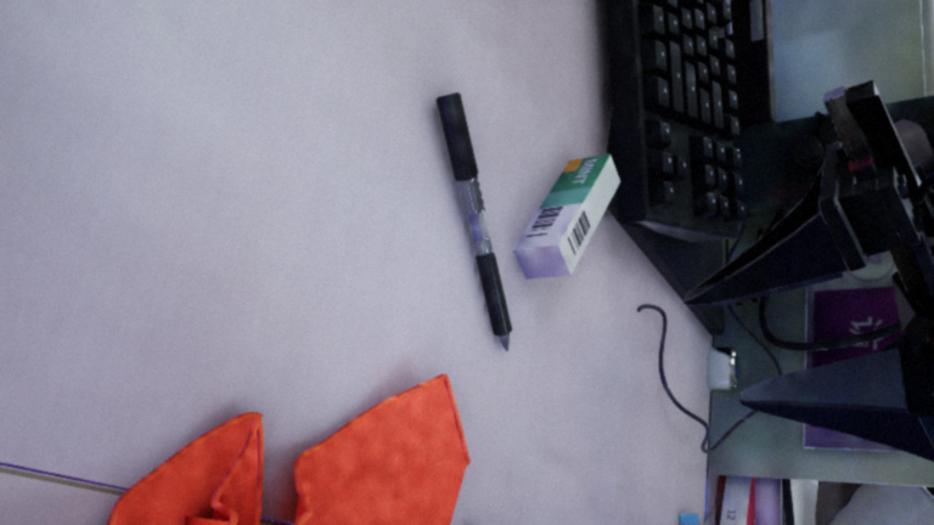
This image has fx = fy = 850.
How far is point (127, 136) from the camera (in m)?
0.26
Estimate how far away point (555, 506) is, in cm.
45.8
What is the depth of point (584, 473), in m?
0.49
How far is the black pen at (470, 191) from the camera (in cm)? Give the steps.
True size ~ 13.0 cm
Endpoints: (447, 93), (508, 350)
Apparent size = sqrt((508 - 447)**2 + (350 - 93)**2) = 264 px
Depth = focal length * true size / apparent size = 850 * 13.0 / 264 = 41.9 cm
